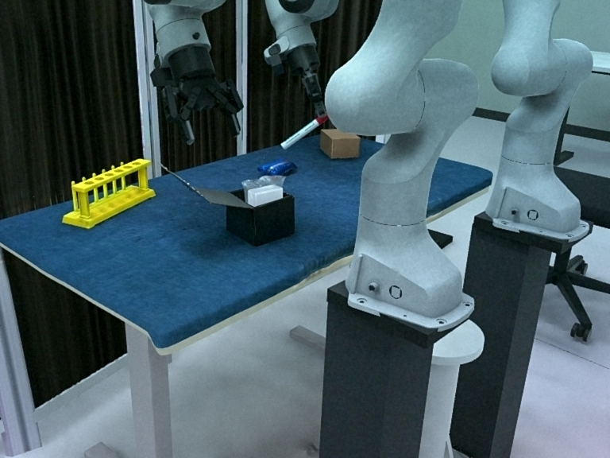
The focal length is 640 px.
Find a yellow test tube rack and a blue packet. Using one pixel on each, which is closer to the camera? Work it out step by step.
Yellow test tube rack: pixel (101, 206), depth ≈ 143.0 cm
Blue packet: pixel (272, 169), depth ≈ 169.0 cm
Depths: 143.0 < 169.0
Closer: yellow test tube rack
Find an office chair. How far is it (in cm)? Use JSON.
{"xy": [557, 276], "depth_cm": 258.1}
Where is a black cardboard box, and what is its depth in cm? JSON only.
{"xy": [270, 224], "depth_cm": 130.0}
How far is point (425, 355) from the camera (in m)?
1.156
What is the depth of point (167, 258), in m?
1.234
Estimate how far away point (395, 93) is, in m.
0.911
